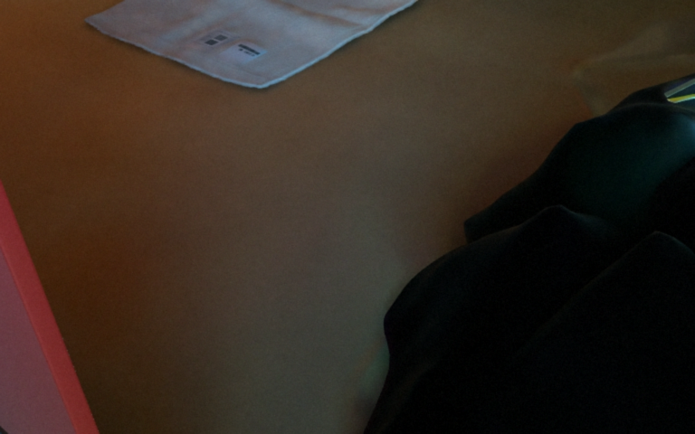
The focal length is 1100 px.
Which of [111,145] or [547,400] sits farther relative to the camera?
[111,145]

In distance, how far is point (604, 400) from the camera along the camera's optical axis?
537 millimetres

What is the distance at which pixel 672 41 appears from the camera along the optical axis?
0.993 meters

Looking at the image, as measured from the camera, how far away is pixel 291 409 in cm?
67.9

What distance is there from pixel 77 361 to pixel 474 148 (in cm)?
35.7

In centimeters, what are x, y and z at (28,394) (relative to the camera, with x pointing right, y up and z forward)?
(-13.2, -7.3, 45.2)

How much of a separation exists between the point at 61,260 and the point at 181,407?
209 mm

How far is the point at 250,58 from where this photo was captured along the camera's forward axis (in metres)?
1.073

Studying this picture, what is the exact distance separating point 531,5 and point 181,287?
499mm

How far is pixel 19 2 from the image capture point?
1293 millimetres

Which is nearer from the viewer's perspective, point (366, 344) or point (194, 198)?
point (366, 344)

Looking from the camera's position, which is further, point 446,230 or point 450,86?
point 450,86

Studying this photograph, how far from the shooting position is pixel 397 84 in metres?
0.999

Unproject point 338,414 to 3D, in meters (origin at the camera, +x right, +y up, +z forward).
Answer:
(-0.005, -0.121, 0.669)

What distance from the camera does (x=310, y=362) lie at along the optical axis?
0.711 meters

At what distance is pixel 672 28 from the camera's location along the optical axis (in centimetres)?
101.2

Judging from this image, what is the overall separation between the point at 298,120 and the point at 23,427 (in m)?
0.523
